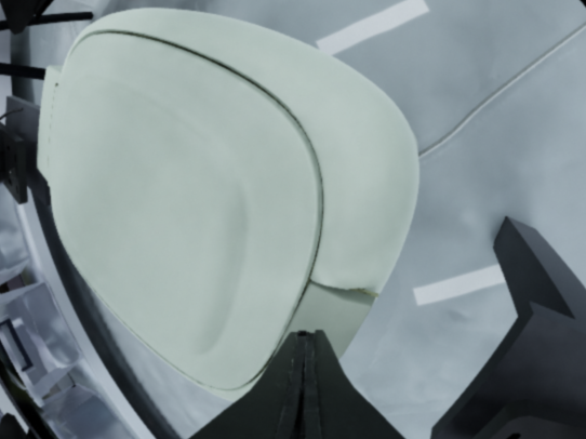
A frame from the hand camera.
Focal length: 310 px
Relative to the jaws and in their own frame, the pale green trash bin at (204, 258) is 0.046 m left, 0.008 m up and 0.042 m forward.
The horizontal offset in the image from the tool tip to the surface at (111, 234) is 0.118 m left.
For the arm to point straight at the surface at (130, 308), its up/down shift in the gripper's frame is 0.046 m down.
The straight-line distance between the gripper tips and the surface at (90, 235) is 0.168 m.
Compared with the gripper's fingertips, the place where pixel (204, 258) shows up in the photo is higher.
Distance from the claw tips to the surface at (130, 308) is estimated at 0.143 m.
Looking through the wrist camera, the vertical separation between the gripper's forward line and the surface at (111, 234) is 0.006 m up.
